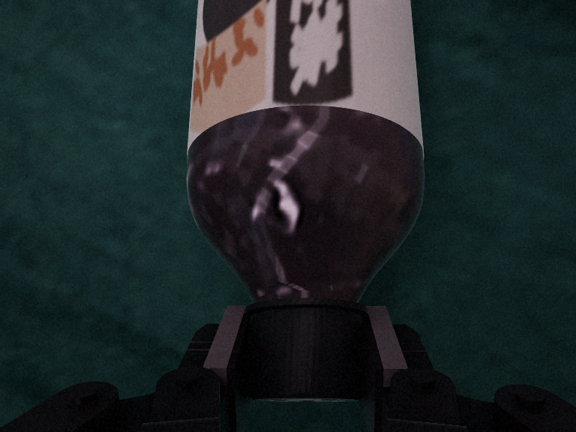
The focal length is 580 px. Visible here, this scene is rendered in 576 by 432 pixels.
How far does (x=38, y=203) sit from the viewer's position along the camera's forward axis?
23.6 centimetres

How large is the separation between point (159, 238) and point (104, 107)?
5.8cm

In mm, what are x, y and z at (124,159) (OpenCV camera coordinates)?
(-67, -23, 236)

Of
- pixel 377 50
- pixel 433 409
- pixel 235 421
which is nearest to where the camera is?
pixel 433 409

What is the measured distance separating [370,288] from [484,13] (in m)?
0.12

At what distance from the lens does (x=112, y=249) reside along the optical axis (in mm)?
235

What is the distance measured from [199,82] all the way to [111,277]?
11.2cm

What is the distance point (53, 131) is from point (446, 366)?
0.18 meters

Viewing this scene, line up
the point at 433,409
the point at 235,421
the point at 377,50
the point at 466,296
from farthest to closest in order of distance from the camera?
1. the point at 466,296
2. the point at 377,50
3. the point at 235,421
4. the point at 433,409

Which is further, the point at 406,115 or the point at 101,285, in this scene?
the point at 101,285

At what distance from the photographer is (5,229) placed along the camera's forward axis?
236mm

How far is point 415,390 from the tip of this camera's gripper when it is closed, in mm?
47

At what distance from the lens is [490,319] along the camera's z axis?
228 millimetres

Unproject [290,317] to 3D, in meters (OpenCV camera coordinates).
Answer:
(0.001, 0.024, 0.134)

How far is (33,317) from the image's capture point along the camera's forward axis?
23.5cm

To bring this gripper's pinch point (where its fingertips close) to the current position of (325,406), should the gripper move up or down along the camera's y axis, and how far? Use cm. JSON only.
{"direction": "down", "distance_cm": 4.1}

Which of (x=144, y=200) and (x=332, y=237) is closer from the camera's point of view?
(x=332, y=237)

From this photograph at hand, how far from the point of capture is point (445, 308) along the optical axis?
9.01 inches

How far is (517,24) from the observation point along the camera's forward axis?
0.23m

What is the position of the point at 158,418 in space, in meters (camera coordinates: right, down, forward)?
(-0.022, 0.035, 0.100)

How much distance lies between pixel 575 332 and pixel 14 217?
0.752ft

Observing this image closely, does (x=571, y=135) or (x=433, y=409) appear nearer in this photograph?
(x=433, y=409)

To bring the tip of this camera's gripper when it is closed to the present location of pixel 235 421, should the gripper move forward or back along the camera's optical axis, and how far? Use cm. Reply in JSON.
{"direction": "back", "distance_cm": 2.9}

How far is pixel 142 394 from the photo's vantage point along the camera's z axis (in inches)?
9.14

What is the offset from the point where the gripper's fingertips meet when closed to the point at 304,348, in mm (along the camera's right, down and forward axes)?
(-1, -5, -19)

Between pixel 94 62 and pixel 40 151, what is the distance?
43mm

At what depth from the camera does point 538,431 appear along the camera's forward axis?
0.310ft
